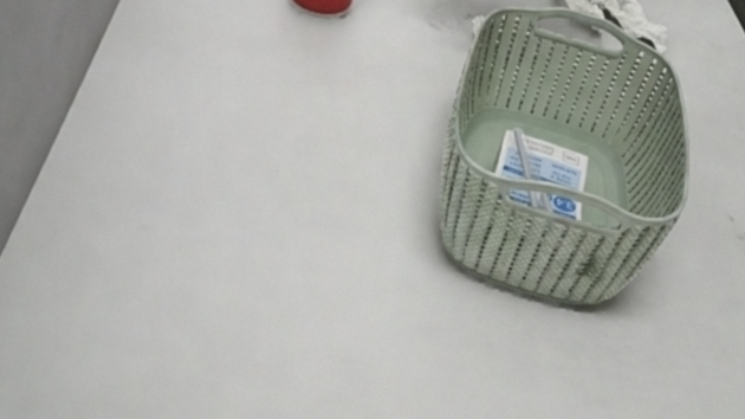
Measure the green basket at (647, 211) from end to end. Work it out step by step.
Physical span ≈ 15.8 cm
Opposite edges: (448, 125), (687, 185)
Span in the image = √((687 − 448)² + (185 − 125)²) = 246 px
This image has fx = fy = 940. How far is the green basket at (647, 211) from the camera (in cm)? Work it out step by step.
Depth = focal length × physical span / span in the image = 940 × 15.8 / 246 = 60.4 cm
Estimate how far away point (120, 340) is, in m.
0.52
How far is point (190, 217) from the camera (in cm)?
60.0
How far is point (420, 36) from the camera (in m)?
0.83
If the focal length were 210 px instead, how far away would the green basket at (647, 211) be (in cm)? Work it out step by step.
Depth = focal length × physical span / span in the image = 210 × 15.8 / 246 = 13.5 cm
